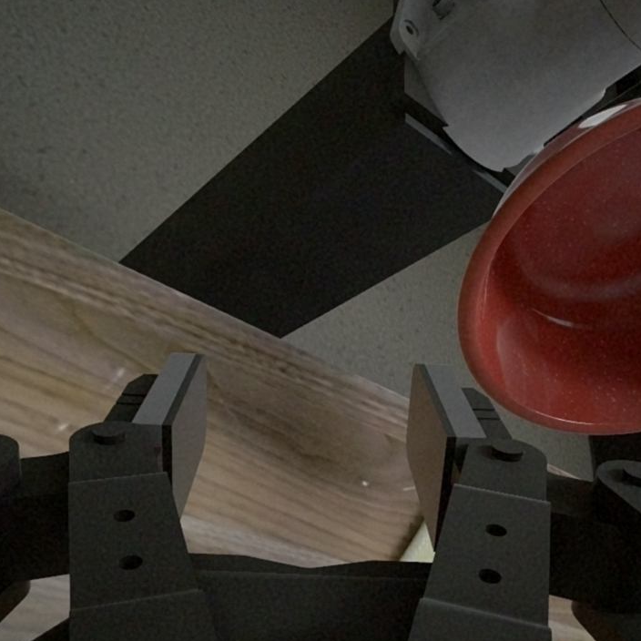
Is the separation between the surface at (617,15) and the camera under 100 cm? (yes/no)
Yes.
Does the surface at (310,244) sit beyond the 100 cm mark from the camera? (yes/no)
No.
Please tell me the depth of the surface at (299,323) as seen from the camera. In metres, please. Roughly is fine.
That's 0.85 m.
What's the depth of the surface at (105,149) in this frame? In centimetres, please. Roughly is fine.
Close to 150 cm.
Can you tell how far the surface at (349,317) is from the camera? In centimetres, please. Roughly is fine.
I'd say 180 cm.
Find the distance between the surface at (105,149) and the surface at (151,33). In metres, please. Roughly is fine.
About 0.38 m.
